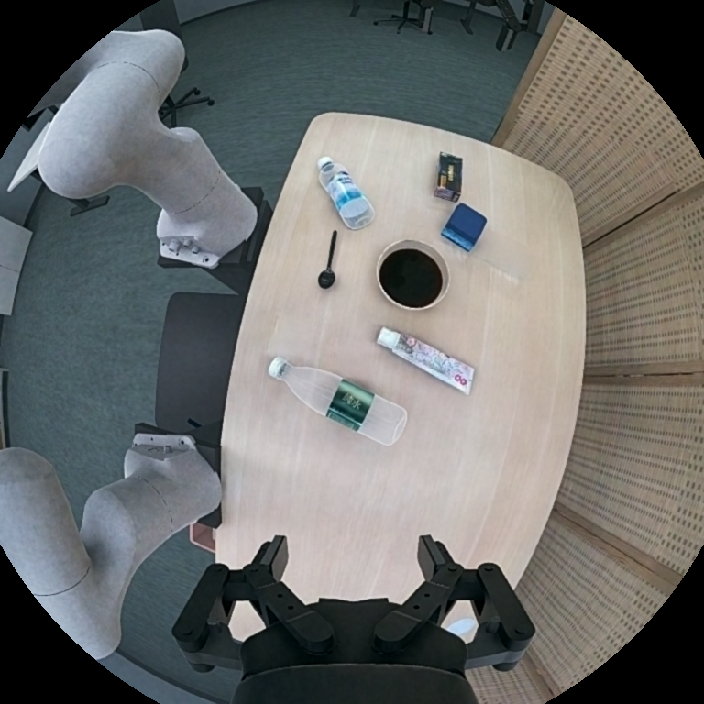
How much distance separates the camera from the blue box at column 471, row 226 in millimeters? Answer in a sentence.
It's roughly 423 mm from the lens.
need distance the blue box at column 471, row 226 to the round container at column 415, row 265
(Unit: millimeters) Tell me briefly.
Just about 133 mm.
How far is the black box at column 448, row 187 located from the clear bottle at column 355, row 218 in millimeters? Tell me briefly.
Just about 207 mm.
